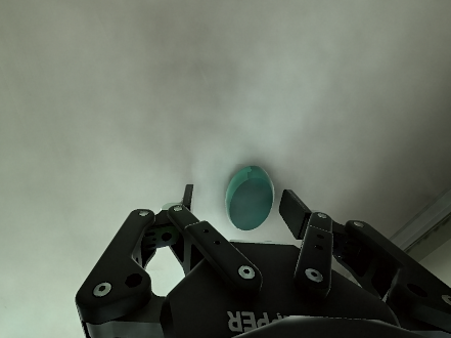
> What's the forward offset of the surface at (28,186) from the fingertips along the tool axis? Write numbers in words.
One centimetre
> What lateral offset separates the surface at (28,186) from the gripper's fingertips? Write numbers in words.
Eighteen centimetres left
